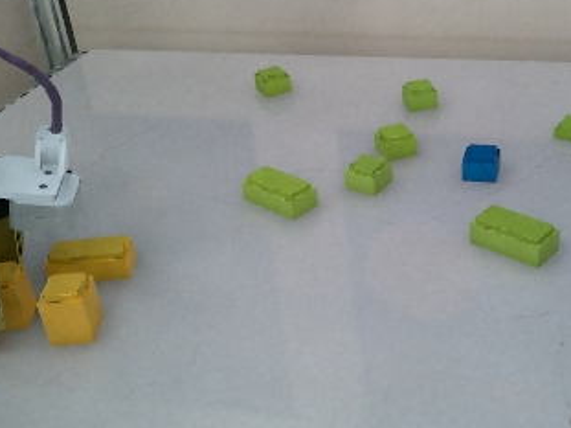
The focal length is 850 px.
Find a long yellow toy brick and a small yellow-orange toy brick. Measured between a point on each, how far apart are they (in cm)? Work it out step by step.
Long yellow toy brick: pixel (103, 258), depth ≈ 67.1 cm
Small yellow-orange toy brick: pixel (78, 318), depth ≈ 60.0 cm
Offset in the image plane ≈ 4.0 cm
Depth offset = 67.1 - 60.0 = 7.1 cm
Distance = sqrt(offset in the image plane^2 + depth offset^2) = sqrt(4.0^2 + 7.1^2) = 8.1 cm
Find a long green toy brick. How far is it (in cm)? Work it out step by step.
Pixel: (278, 191)
Opposite edges: (246, 179), (315, 207)
Span in pixels = sqrt((315 - 246)^2 + (207 - 179)^2) = 74 px
Physical span ≈ 6.8 cm
Depth = focal length * physical span / span in pixels = 850 * 6.8 / 74 = 78.1 cm
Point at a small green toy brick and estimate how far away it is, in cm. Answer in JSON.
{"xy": [393, 142], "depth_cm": 81.2}
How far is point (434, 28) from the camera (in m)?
1.061
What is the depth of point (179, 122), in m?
0.931
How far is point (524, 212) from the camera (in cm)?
72.7
